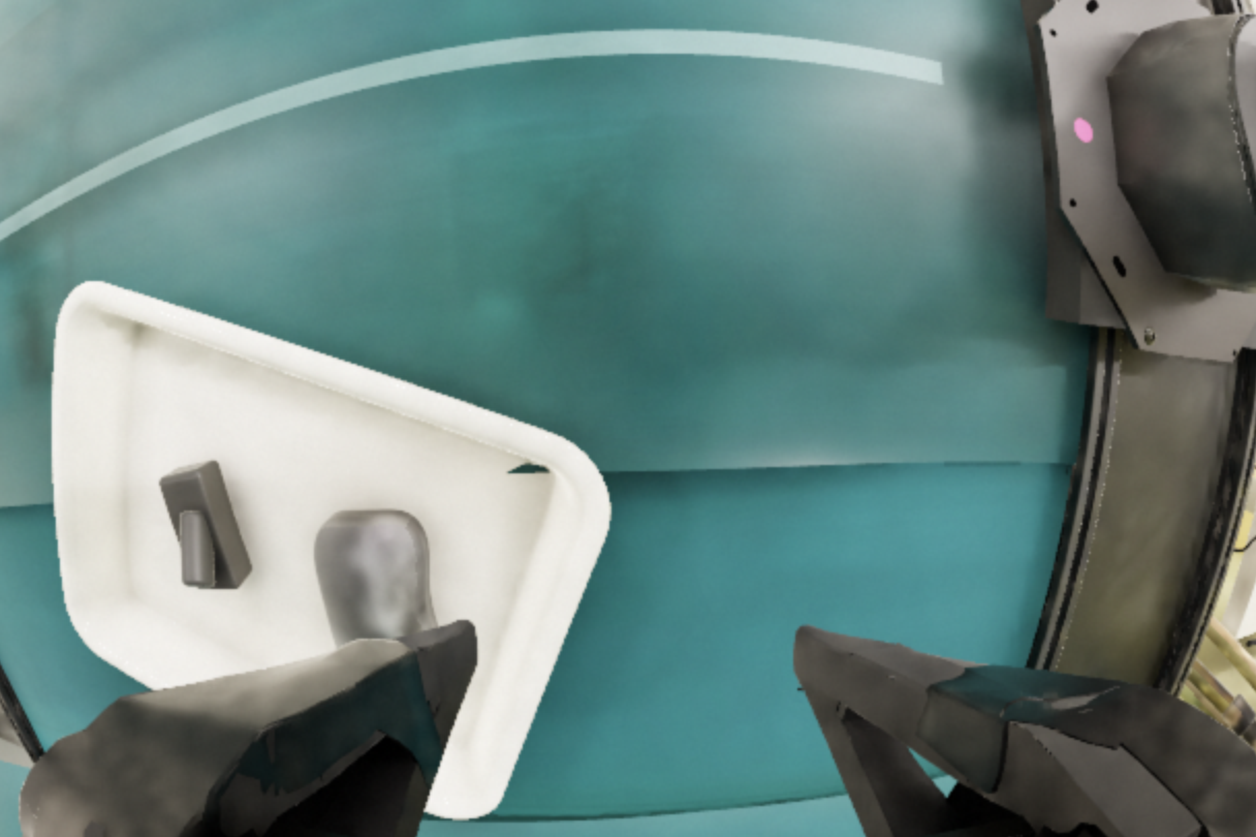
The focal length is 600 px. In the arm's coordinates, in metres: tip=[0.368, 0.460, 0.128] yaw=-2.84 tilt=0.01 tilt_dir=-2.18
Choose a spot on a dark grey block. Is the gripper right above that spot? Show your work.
Dark grey block: pixel (199, 519)
Going straight down, the gripper lands at: (629, 454)
Gap right in the picture ≈ -0.211 m
Gap up in the picture ≈ -0.022 m
Picture right, in the arm's axes = (cos(yaw), sin(yaw)) = (cos(-2.84), sin(-2.84)) = (-0.955, -0.297)
Picture up, in the arm's axes = (-sin(yaw), cos(yaw)) = (0.297, -0.955)
Move = gap right · picture right + gap up · picture up = -0.211 · (-0.955, -0.297) + (-0.022) · (0.297, -0.955) = (0.195, 0.084) m
Target = tip + move = (0.368, 0.460) + (0.195, 0.084) = (0.563, 0.544) m
Distance to move = √(0.195² + 0.084²) = 0.212 m
Lined up (within 0.02 m)? 0.212 ≥ 0.02, so no
